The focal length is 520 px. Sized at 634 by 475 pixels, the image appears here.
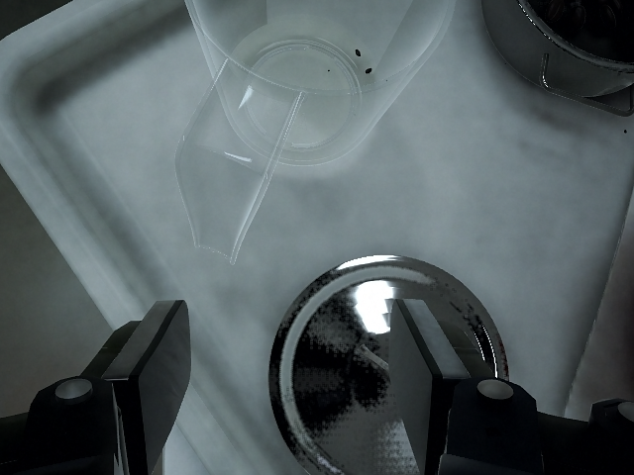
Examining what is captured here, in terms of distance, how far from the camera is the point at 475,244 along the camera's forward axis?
232mm

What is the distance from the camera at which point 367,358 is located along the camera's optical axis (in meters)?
0.21

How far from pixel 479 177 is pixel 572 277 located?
5.9 centimetres

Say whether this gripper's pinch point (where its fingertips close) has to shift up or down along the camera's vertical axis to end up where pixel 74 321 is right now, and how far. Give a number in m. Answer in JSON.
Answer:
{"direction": "down", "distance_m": 0.122}

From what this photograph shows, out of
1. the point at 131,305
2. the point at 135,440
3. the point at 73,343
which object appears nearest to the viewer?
the point at 135,440

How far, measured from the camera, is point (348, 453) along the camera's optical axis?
21.0 cm

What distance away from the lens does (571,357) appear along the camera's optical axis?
228 millimetres

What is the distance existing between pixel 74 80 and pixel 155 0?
0.162ft

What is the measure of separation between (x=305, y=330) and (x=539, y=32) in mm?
155

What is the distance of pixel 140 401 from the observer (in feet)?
0.29

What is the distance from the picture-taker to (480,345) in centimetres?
22.4

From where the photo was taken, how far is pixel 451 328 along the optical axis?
11.5 centimetres

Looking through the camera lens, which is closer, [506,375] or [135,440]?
[135,440]

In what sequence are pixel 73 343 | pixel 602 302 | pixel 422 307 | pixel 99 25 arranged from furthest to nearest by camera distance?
pixel 73 343 → pixel 602 302 → pixel 99 25 → pixel 422 307

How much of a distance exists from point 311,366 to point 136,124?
128 millimetres

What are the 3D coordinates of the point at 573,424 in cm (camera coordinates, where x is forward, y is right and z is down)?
(8.3, 4.0, 2.9)

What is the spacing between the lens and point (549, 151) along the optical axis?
244mm

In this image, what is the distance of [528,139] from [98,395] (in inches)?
8.73

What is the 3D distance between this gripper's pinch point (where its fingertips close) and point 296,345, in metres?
0.09

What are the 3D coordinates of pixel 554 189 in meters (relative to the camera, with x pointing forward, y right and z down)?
(0.241, 0.107, -0.022)

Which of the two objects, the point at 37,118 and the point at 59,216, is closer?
the point at 59,216

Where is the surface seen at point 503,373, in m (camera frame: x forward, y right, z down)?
(0.221, 0.077, 0.057)

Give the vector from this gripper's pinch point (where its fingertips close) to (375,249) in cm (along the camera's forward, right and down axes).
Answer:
(9.8, 3.2, -1.8)

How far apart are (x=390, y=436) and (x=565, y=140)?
6.11 inches

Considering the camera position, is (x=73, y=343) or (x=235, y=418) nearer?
(x=235, y=418)

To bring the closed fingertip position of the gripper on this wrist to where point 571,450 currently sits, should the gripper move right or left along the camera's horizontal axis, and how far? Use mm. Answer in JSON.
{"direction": "right", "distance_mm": 43}

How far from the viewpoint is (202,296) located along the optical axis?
216 millimetres
